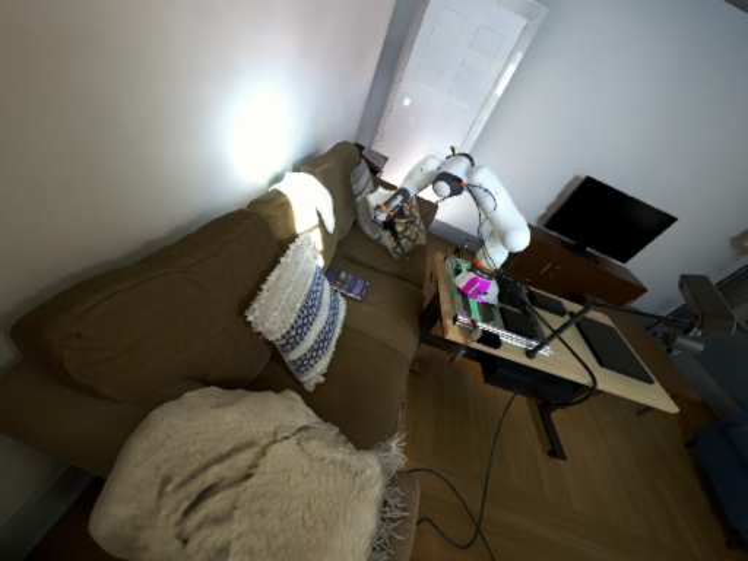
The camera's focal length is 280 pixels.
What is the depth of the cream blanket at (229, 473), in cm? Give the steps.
Physical size ≈ 54.4 cm
Opposite edges: (109, 473), (395, 473)
Apparent size = 395 − 109 = 286 px
Depth = focal length × physical size / apparent size = 280 × 54.4 / 286 = 53.3 cm
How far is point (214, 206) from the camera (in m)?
1.064
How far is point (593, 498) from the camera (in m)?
1.603
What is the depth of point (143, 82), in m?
0.622
